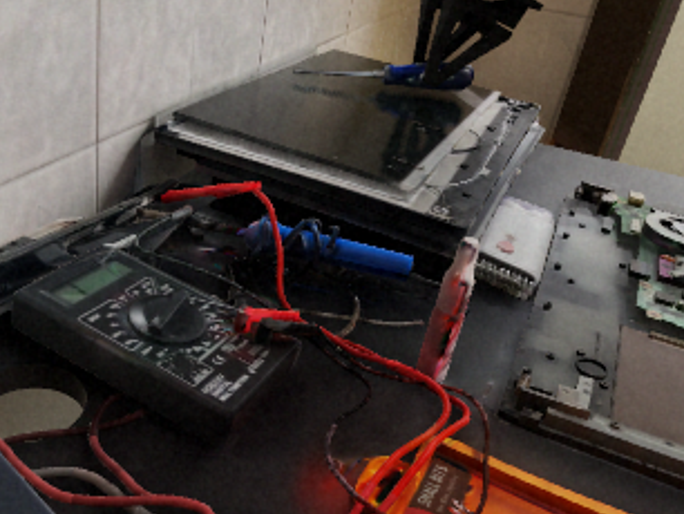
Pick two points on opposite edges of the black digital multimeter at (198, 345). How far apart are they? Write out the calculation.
Actual size ~ 12.7 cm
Edges: (62, 266), (274, 390)
Size in pixels = sqrt((274 - 62)**2 + (390 - 266)**2) = 246 px
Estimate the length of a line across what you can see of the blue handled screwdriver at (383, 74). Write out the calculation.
Actual size ~ 16.6 cm
Edges: (295, 70), (473, 79)
Size in pixels = sqrt((473 - 295)**2 + (79 - 70)**2) = 178 px
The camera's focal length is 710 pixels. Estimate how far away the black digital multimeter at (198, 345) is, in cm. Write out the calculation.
Distance = focal length * actual size / size in pixels = 710 * 12.7 / 246 = 36.7 cm
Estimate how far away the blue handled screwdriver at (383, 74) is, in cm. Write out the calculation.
Distance = focal length * actual size / size in pixels = 710 * 16.6 / 178 = 66.2 cm
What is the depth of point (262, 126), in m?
0.533
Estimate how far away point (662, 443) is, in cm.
33.6
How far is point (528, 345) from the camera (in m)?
0.413
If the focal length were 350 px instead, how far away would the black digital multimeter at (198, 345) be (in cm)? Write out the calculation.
Distance = focal length * actual size / size in pixels = 350 * 12.7 / 246 = 18.1 cm
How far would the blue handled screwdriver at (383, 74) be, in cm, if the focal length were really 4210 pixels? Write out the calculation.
Distance = focal length * actual size / size in pixels = 4210 * 16.6 / 178 = 392.6 cm
